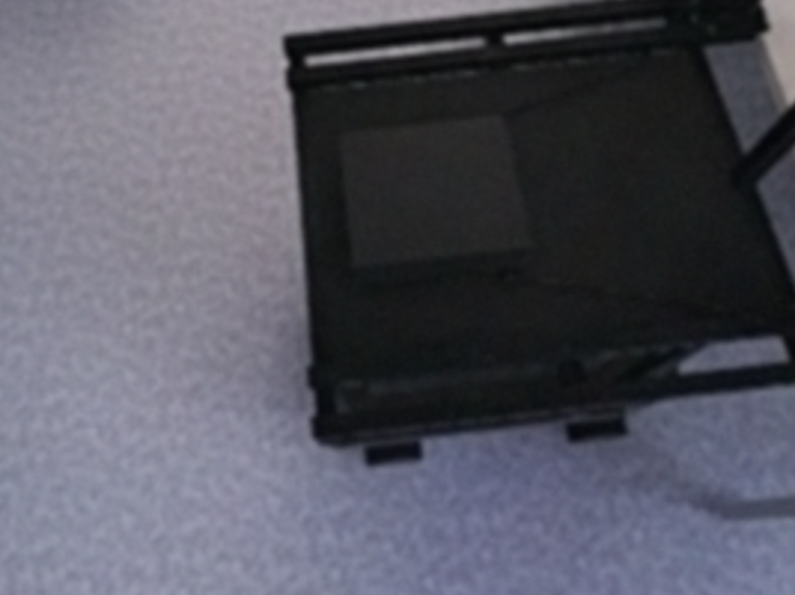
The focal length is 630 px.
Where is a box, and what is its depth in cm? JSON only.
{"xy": [430, 168], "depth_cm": 94.8}
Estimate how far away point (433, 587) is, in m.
1.443
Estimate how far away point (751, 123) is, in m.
1.876
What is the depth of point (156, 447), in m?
1.580
